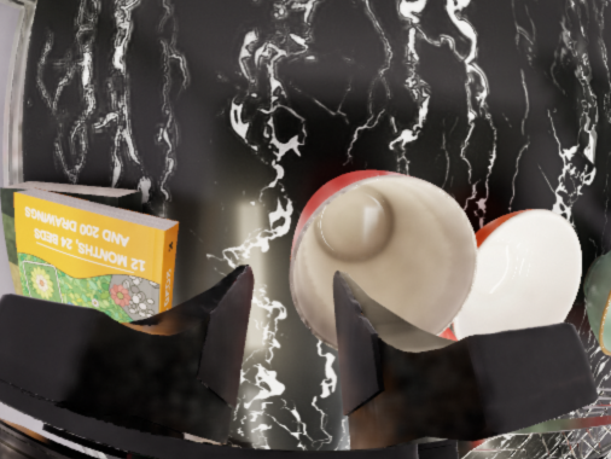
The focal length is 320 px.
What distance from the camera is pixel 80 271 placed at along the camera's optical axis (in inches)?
6.87

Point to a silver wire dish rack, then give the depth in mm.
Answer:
(558, 424), 152 mm

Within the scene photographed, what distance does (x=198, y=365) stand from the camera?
2.91 inches

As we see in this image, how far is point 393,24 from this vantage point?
0.629 ft

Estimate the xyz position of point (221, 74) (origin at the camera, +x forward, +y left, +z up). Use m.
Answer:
(0.201, 0.058, 0.108)

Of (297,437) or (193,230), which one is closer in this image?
(193,230)

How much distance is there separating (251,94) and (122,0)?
144mm

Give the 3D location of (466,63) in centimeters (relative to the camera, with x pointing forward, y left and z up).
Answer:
(19.8, -12.1, 12.4)

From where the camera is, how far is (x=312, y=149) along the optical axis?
0.214m

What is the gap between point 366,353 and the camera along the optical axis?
8.0 centimetres

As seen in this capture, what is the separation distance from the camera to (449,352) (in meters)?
0.038

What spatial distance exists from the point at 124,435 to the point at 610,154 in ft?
1.260

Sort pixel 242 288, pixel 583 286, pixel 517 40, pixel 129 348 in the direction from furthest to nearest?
1. pixel 583 286
2. pixel 517 40
3. pixel 242 288
4. pixel 129 348

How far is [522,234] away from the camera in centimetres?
21.3

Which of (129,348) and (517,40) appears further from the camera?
(517,40)

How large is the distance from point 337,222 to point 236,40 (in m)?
0.148

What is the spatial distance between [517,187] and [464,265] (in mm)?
141

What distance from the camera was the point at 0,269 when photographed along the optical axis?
24.3 centimetres
